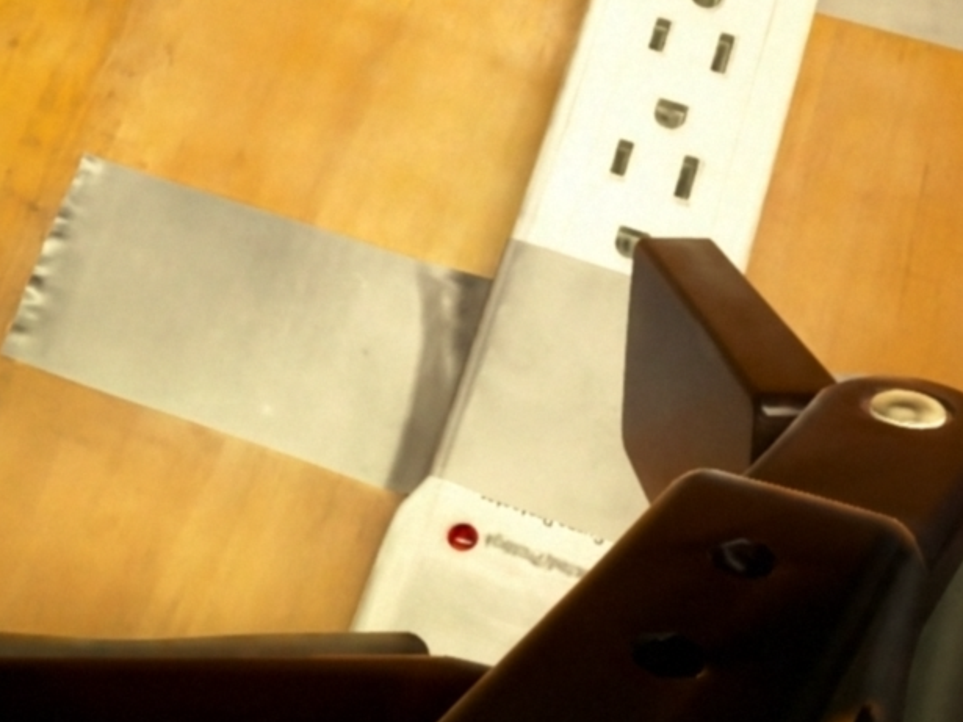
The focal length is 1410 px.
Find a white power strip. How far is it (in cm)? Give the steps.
Position in the image: (630, 121)
Endpoints: (570, 57), (784, 122)
Span in pixels = √((784 − 570)² + (122 − 57)²) = 224 px
Actual span ≈ 4.3 cm
Depth = focal length × actual span ÷ span in pixels = 1410 × 4.3 ÷ 224 = 27.1 cm
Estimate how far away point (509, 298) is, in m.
0.26
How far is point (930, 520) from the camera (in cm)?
7.5
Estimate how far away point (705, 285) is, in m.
0.12
